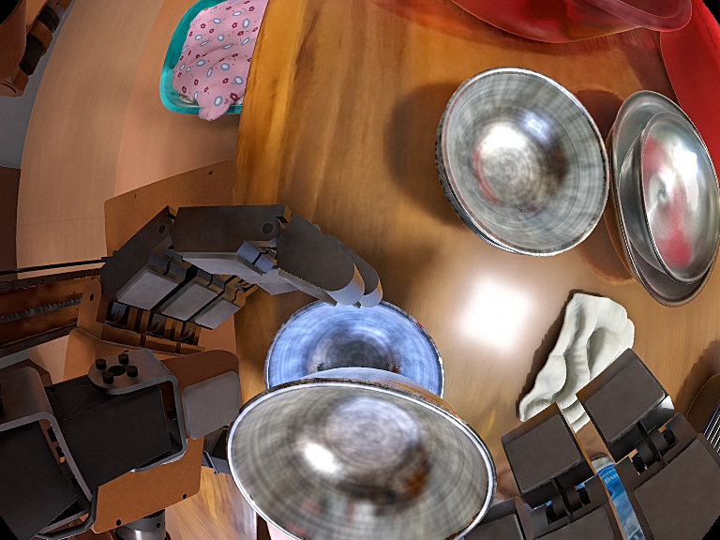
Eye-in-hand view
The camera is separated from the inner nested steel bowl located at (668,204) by 181 mm.
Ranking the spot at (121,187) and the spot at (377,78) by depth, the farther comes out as the spot at (121,187).
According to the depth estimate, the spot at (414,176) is 221 mm from the camera.
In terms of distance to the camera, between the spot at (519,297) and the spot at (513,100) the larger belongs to the spot at (519,297).
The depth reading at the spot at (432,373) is 185 mm.
